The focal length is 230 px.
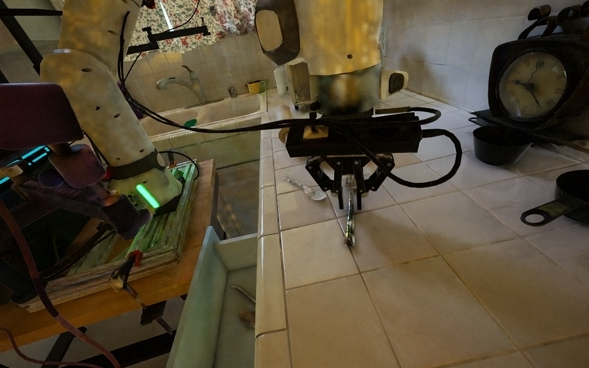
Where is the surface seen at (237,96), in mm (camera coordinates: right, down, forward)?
(-377, -578, 1486)

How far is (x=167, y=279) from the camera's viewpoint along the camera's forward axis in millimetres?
486

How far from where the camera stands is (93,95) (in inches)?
17.05

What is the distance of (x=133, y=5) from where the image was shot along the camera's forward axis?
478 mm

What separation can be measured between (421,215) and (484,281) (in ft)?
0.40

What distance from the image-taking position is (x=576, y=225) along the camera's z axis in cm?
30.4

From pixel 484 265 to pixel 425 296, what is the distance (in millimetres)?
90

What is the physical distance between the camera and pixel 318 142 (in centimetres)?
23.7

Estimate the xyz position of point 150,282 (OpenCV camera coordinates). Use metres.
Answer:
(-0.310, 0.213, 0.486)

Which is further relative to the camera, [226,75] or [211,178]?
[226,75]

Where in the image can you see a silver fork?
(350, 237)

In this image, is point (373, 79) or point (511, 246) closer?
point (373, 79)

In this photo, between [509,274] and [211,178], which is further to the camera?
[211,178]

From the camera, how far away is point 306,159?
602mm

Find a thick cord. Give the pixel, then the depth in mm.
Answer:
(67, 263), 505 mm

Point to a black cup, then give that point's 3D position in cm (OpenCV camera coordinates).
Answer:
(509, 148), at (37.8, -6.3, 39.7)

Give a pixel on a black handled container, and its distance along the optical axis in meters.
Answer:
[573, 192], 0.343 meters

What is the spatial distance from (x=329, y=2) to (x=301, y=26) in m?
0.04

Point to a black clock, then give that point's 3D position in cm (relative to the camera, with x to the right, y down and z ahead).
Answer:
(550, 73), at (46.1, -19.9, 40.6)

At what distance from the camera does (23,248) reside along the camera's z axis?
0.569 feet

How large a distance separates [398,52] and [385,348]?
3.534 ft

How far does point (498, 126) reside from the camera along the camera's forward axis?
1.532 ft
